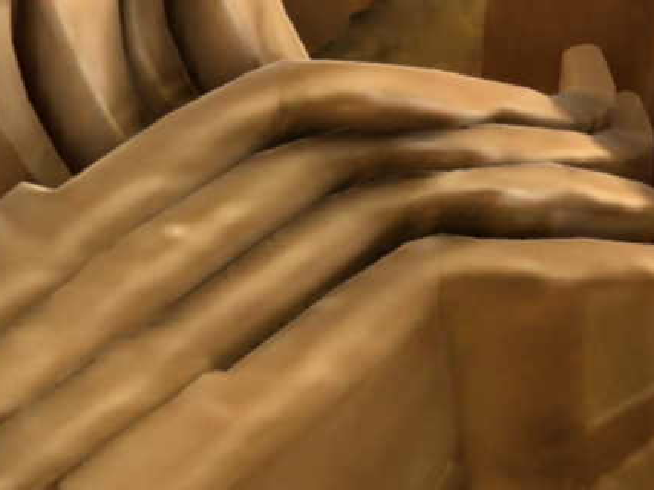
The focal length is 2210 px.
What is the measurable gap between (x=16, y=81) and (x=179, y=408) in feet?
0.262

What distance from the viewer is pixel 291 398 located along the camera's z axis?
419 mm

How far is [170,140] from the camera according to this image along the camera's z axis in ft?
1.449

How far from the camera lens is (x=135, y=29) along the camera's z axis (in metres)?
0.456

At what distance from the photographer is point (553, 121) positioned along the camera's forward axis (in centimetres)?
44.9

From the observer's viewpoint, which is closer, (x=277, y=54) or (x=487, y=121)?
(x=487, y=121)

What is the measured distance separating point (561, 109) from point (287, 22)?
61 millimetres

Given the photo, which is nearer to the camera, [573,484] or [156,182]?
[156,182]

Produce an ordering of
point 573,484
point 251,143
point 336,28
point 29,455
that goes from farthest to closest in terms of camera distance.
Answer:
point 336,28
point 573,484
point 251,143
point 29,455

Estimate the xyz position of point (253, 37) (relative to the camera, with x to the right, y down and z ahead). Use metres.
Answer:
(-0.015, -0.043, 0.459)

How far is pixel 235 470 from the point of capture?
0.412 meters

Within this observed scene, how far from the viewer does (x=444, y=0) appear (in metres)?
0.780

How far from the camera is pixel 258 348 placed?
42.8 cm

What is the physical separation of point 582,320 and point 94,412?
0.097 m

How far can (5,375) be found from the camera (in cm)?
42.0

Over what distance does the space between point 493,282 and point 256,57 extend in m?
0.075

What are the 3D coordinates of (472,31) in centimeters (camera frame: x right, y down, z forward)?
(5.1, -7.5, 77.8)
